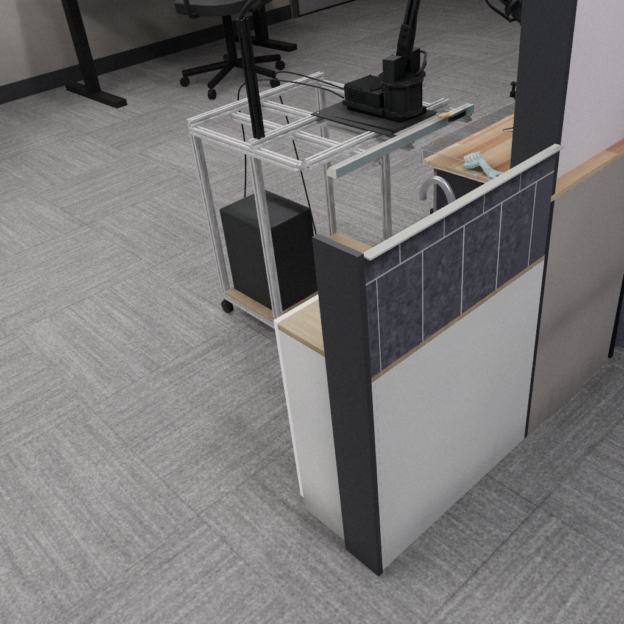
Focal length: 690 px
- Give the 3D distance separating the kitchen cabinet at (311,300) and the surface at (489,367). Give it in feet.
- 1.2 feet
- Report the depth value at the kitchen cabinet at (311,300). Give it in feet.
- 4.0 feet
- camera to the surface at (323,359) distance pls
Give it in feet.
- 3.7 feet
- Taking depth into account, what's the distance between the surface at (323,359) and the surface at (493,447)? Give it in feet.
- 1.8 feet
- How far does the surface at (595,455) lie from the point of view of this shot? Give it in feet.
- 4.9 feet
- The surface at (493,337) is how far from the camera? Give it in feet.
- 4.1 feet
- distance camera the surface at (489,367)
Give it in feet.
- 4.3 feet
